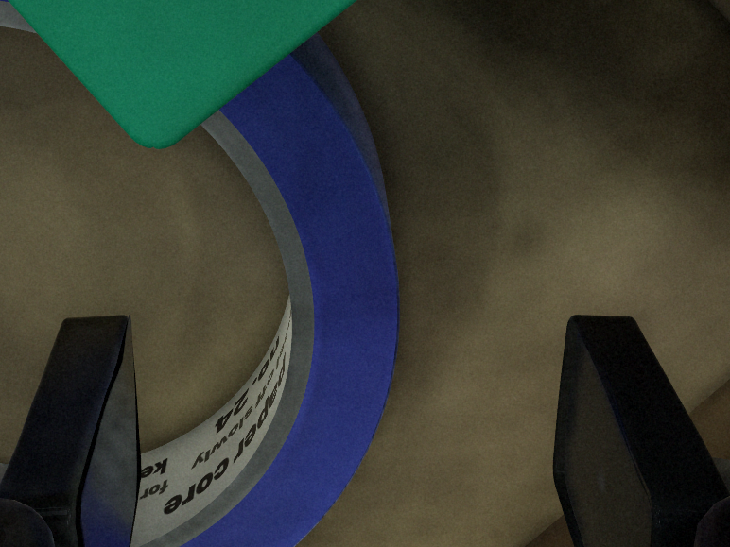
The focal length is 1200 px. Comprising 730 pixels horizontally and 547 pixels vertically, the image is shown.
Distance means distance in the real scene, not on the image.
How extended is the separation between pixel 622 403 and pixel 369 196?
4.4 centimetres

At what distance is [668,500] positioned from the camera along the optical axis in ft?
0.324

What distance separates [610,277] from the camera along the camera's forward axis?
0.178 metres

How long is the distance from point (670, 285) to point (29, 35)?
97mm

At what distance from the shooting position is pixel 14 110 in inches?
6.40

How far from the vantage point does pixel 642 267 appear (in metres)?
0.178

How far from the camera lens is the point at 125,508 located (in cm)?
12.3

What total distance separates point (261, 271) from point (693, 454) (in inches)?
3.28

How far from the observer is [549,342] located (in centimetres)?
18.2

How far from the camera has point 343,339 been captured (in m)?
0.151

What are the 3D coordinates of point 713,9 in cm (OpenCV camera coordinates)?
(4.6, -3.5, 16.3)

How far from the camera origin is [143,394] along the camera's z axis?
182 millimetres

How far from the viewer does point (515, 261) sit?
0.176 m

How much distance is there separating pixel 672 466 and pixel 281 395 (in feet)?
0.207

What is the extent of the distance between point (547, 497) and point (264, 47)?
0.453 feet

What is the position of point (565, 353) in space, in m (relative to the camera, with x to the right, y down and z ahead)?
(0.022, 0.009, 0.134)

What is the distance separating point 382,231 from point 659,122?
48 millimetres

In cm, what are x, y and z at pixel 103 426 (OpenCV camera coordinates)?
(-2.4, 1.4, 10.8)
